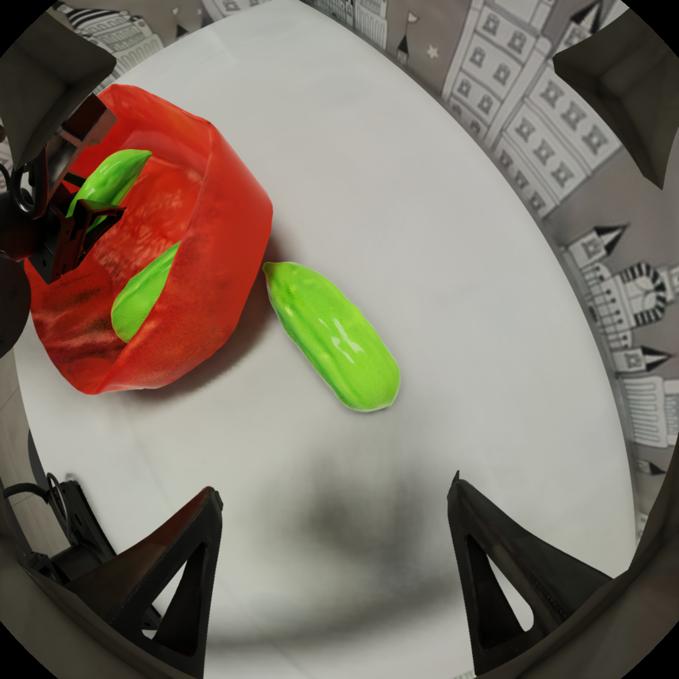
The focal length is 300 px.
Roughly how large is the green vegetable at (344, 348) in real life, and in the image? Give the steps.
Physical size ≈ 11.7 cm
Opposite edges: (276, 262), (390, 406)
Size in pixels = sqrt((390 - 276)^2 + (406 - 262)^2) = 184 px
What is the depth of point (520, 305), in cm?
21.4
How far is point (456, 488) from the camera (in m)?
0.087
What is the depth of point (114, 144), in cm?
23.0
